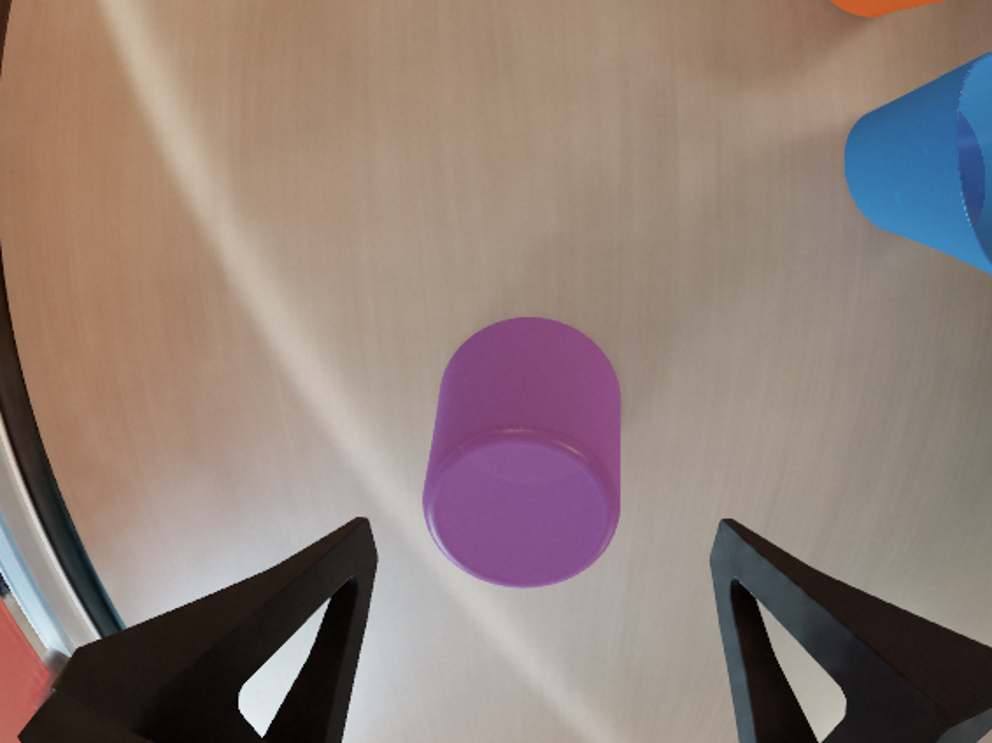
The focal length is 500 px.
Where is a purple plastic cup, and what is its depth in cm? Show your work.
Position in the image: (493, 500)
Edge pixels: (429, 452), (620, 452)
Span in pixels = 620 - 429 = 191 px
Physical span ~ 5.5 cm
Distance = focal length * physical span / span in pixels = 500 * 5.5 / 191 = 14.4 cm
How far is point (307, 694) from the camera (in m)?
0.084
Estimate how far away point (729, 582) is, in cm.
9.8
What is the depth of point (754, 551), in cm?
8.7
